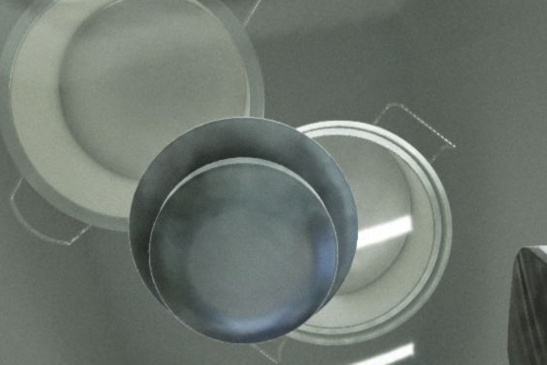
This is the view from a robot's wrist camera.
> What is the full left/right, up/down, forward/back move of the jaws toward point (x=305, y=168)?
2.0 centimeters to the right, then 0.4 centimeters up, then 6.6 centimeters forward.
> What is the full left/right, up/down, forward/back move of the jaws toward point (x=219, y=286)?
0.3 centimeters to the left, then 2.0 centimeters down, then 4.2 centimeters forward.
> What is the full left/right, up/down, forward/back move of the jaws toward point (x=154, y=177)?
2.2 centimeters to the left, then 0.1 centimeters up, then 6.8 centimeters forward.
